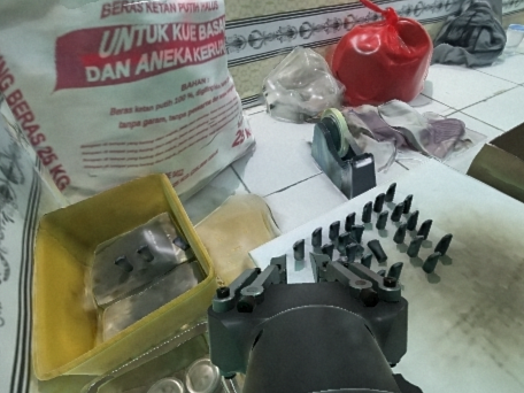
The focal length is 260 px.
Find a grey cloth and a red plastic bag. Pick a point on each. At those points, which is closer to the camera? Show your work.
Grey cloth: at (476, 47), depth ≈ 91.4 cm
Red plastic bag: at (377, 67), depth ≈ 64.6 cm
Depths: 64.6 < 91.4
Closer: red plastic bag
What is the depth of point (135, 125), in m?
0.334
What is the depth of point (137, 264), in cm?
32.3
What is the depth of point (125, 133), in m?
0.335
